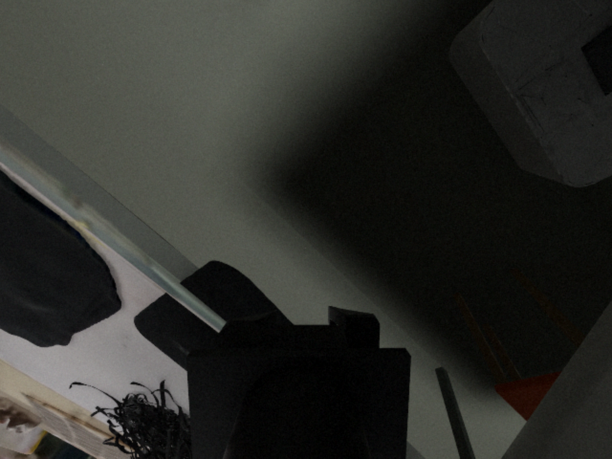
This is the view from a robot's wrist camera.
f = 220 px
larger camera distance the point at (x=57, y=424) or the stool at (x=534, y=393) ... point at (x=57, y=424)
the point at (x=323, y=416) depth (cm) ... 7.5
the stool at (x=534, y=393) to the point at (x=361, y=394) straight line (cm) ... 96.1
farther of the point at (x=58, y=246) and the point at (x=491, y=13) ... point at (x=491, y=13)
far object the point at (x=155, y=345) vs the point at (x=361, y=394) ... point at (x=155, y=345)
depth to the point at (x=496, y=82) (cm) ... 51.0
